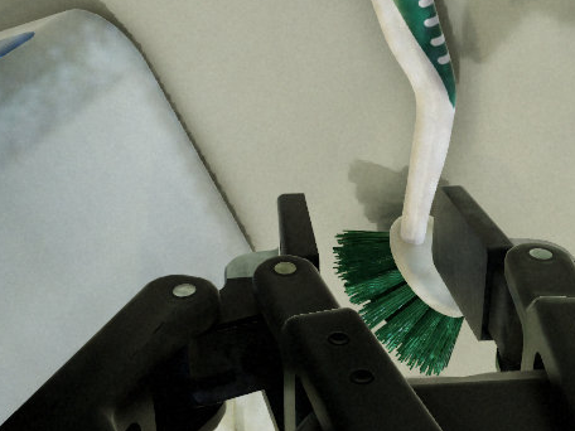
Question: Checking: how far is the spot at pixel (260, 64) from the spot at pixel (363, 298) (centimetres)? Format: JSON
Answer: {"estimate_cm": 9.2}

Question: Checking: how far is the spot at pixel (212, 285) from the spot at pixel (433, 62) (centimetres)? Format: JSON
Answer: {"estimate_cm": 10.1}

Question: Checking: how far is the spot at pixel (299, 349) from the spot at pixel (3, 296) (centimetres)? Format: JSON
Answer: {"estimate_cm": 17.9}

